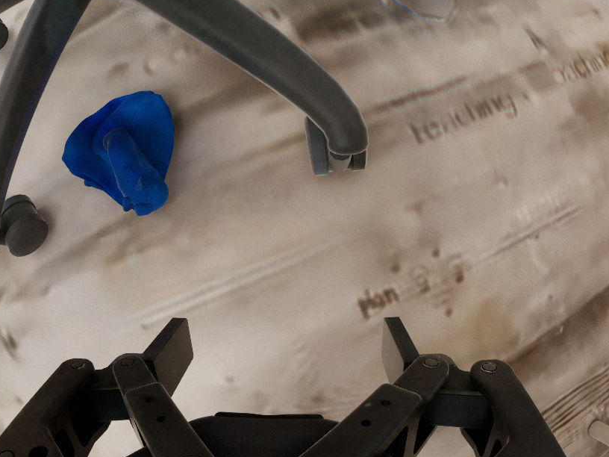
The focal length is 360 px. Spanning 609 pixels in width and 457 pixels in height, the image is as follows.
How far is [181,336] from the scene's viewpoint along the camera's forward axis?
14.0cm

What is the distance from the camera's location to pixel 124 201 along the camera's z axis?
0.984 feet

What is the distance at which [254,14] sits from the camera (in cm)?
24.7

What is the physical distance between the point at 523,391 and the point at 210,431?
8.6cm

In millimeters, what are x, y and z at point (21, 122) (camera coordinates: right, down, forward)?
(-276, -103, 260)

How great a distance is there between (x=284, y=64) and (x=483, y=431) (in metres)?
0.26

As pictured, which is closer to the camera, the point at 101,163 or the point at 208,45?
the point at 208,45

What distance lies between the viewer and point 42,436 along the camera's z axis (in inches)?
2.49

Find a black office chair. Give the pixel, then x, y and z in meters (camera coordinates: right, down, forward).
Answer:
[347,139], at (0.033, -0.069, 0.267)

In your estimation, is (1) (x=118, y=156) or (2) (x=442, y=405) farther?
(1) (x=118, y=156)

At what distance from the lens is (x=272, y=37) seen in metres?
0.25

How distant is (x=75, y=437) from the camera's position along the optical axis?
8.2 cm

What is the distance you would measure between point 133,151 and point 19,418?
0.865ft

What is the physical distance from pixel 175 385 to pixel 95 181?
277 mm

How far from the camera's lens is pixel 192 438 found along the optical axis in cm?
6.8

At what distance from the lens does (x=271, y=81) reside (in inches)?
10.12

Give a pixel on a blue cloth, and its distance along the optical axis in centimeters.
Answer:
(106, 153), 32.0 centimeters

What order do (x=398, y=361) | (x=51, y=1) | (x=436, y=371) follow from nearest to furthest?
1. (x=436, y=371)
2. (x=398, y=361)
3. (x=51, y=1)

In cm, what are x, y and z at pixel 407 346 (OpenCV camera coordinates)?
(3.7, 4.2, 11.9)
